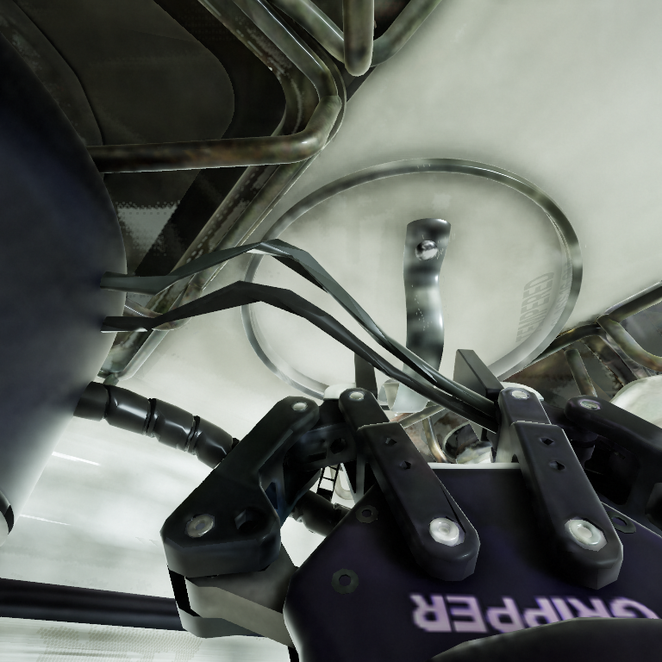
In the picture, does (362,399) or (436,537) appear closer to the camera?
(436,537)

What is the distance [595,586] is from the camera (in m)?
0.064

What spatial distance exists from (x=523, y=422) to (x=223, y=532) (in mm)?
78

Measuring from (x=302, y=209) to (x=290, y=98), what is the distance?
0.037 meters

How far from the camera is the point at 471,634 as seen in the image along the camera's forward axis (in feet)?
0.197

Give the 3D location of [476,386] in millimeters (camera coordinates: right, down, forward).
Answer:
(54, 20, 140)

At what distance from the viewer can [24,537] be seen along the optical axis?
232 millimetres

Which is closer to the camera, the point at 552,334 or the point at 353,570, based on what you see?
the point at 353,570

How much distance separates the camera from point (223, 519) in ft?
0.256

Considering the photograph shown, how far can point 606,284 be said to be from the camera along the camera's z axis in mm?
188

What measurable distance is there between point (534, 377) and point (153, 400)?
0.264 metres

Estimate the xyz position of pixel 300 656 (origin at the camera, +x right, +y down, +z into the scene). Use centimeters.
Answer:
(-0.5, 5.1, 6.0)

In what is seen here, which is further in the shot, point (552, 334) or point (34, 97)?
point (552, 334)

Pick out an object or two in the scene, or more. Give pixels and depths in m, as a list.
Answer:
- grate (294, 159): 0.109 m

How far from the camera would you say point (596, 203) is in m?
0.157

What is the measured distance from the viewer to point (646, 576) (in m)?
0.068

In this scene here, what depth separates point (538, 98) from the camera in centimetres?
12.9

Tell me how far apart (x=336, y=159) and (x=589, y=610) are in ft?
0.468
